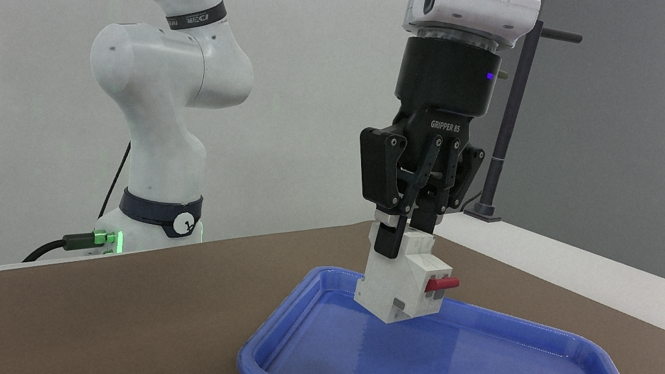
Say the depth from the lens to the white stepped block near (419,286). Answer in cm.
37.8
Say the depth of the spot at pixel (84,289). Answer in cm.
49.5
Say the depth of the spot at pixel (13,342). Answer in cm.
39.5
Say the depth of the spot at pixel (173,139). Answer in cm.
70.3
